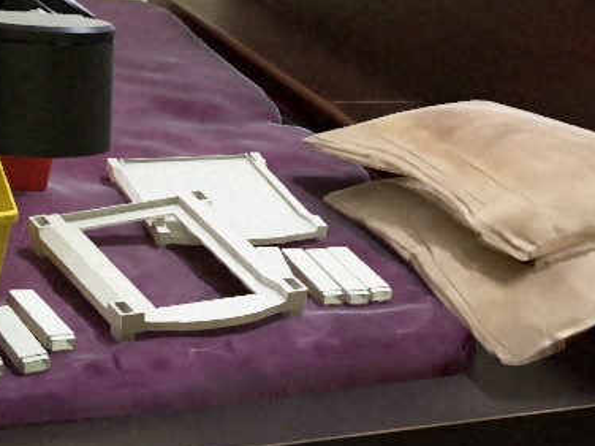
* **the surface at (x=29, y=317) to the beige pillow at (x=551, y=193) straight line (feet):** 2.6
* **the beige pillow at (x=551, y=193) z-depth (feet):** 6.5
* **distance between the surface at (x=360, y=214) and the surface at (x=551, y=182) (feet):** 1.2
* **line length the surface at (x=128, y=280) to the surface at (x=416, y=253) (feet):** 1.6
